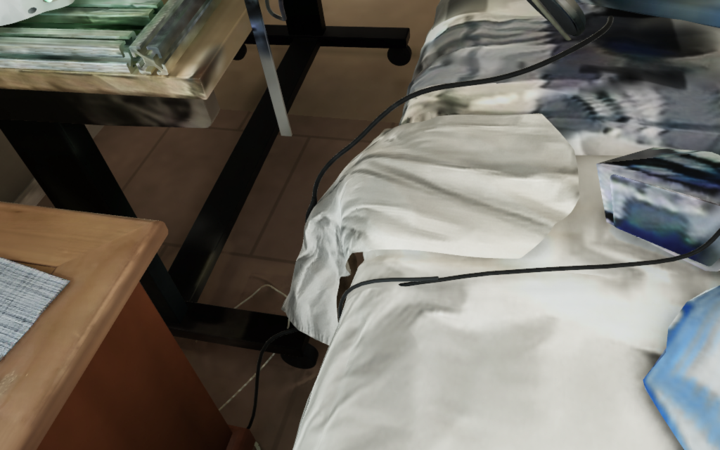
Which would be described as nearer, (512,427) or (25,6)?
(512,427)

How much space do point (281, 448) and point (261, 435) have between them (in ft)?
0.161

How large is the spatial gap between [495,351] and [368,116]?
4.436 feet

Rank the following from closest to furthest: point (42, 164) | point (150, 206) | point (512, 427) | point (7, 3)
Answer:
point (512, 427) < point (7, 3) < point (42, 164) < point (150, 206)

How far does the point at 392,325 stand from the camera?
1.795 feet

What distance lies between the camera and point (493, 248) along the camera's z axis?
57.4cm

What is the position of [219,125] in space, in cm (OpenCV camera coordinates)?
(-42.8, -30.2, 184.7)

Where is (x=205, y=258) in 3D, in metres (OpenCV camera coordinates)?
(-0.341, 0.074, 1.343)

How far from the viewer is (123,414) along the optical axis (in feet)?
2.408

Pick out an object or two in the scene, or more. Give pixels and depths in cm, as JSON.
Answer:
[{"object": "rumpled bed sheet", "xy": [448, 165], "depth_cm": 65.3}]

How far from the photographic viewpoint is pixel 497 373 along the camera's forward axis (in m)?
0.500

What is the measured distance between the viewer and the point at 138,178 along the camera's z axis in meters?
1.717

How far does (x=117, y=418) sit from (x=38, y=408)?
7.32 inches

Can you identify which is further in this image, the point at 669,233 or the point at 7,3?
the point at 7,3

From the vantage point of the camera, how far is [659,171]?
542mm

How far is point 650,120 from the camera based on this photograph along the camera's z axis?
2.185ft

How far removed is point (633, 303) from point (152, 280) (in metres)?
0.850

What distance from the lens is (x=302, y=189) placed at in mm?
1610
